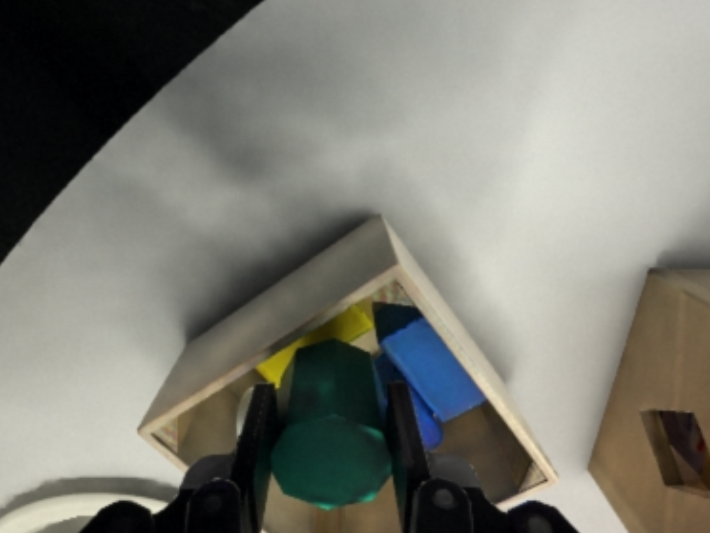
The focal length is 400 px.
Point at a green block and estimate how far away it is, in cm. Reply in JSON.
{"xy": [313, 432], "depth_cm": 12.0}
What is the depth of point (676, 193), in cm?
19.1
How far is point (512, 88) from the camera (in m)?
0.17
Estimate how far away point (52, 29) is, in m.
0.82
